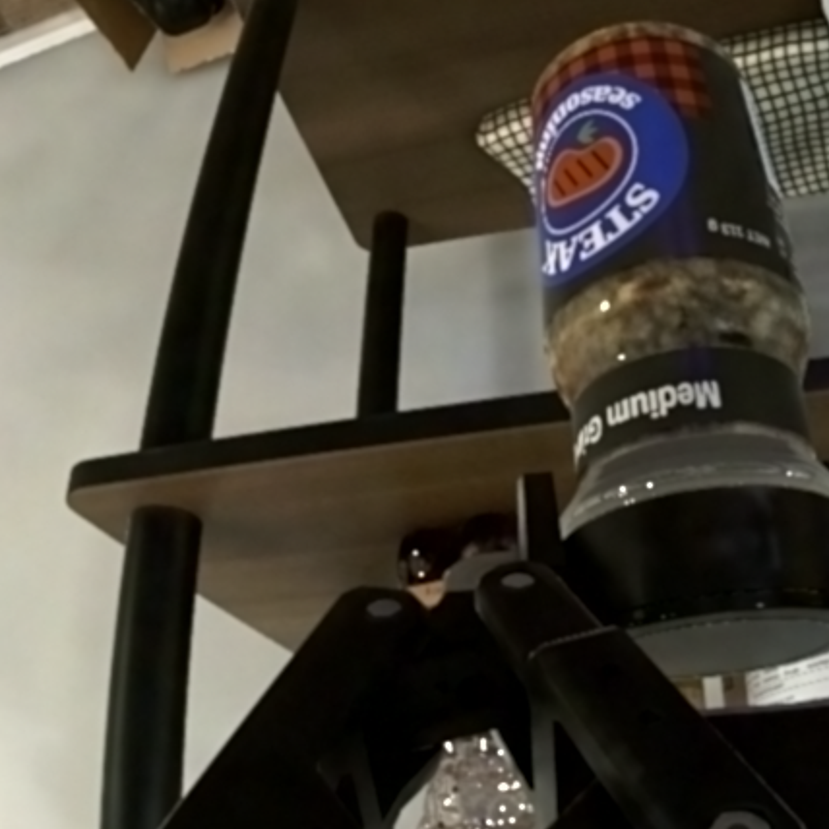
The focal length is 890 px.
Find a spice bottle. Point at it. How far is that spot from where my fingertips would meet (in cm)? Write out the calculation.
Where the fingertips would meet: pixel (686, 507), depth ~ 17.1 cm
Spice bottle: pixel (616, 140), depth ~ 16.0 cm
Forward = object depth - fingertip depth = 16.0 - 17.1 = -1.1 cm
Right of the fingertips ~ -1.4 cm
Down from the fingertips ~ -7.0 cm
Distance = sqrt(forward**2 + right**2 + down**2) = sqrt((-1.1)**2 + (-1.4)**2 + (-7.0)**2) = 7.2 cm
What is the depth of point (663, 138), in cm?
15.8
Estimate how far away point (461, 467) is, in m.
0.287
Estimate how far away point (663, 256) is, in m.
0.147
